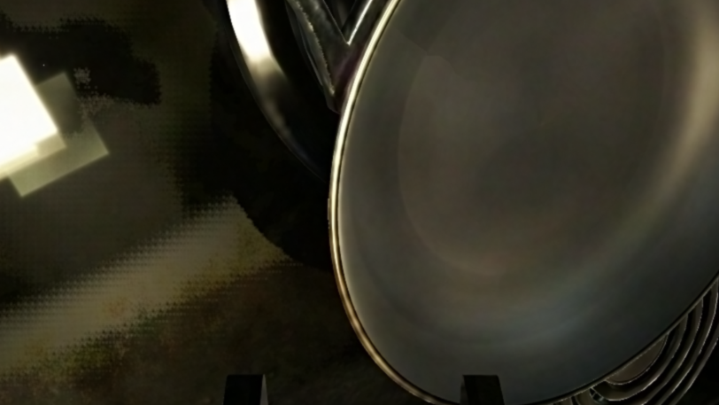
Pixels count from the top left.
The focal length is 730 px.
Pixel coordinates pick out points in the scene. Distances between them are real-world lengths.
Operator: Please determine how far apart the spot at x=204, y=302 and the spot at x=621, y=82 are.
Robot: about 18.2 cm
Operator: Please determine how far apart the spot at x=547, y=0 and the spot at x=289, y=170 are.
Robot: about 10.9 cm
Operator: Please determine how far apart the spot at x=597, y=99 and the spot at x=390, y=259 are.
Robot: about 10.5 cm
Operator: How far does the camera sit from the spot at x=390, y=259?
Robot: about 26.4 cm
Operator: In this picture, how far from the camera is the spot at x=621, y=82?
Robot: about 29.1 cm
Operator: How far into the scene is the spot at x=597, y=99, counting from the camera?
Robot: about 28.8 cm
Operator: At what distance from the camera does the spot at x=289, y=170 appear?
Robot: about 25.6 cm
